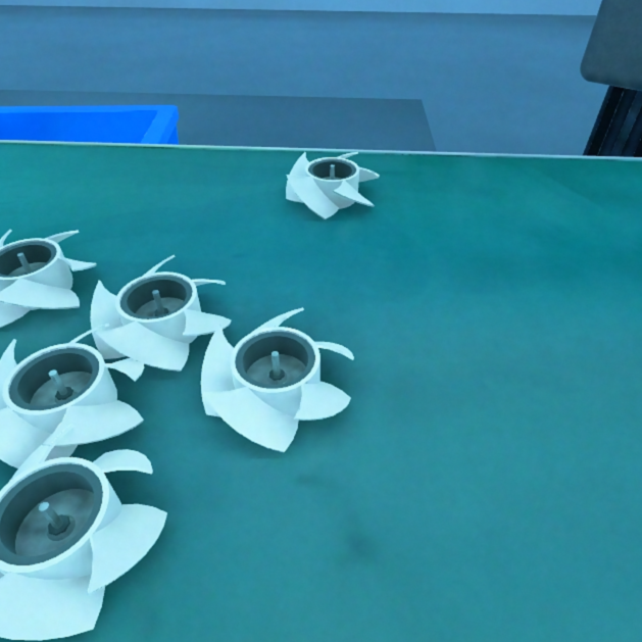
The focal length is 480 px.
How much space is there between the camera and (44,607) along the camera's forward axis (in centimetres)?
9.4

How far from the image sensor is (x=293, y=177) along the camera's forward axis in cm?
21.7

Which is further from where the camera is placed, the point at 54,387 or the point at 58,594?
the point at 54,387

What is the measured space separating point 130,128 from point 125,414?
59.7cm

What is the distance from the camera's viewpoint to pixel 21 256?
0.553 feet

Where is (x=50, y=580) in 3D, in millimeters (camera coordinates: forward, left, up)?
(96, 54, -52)

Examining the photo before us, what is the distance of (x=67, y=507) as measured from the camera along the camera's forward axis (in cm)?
11.1

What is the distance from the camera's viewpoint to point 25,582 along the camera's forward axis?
0.093 metres

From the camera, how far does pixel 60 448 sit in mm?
126

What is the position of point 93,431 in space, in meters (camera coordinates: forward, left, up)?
(0.122, 0.058, -0.028)

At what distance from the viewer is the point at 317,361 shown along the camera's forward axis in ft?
0.439

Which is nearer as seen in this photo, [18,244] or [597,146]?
[18,244]

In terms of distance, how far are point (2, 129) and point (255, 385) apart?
680 millimetres

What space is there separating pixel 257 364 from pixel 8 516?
69mm

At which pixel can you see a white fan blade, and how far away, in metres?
[43, 540], 0.105 metres

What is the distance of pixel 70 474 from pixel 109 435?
0.051 feet

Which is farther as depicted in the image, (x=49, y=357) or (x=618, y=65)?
(x=618, y=65)

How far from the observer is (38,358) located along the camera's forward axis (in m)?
0.135
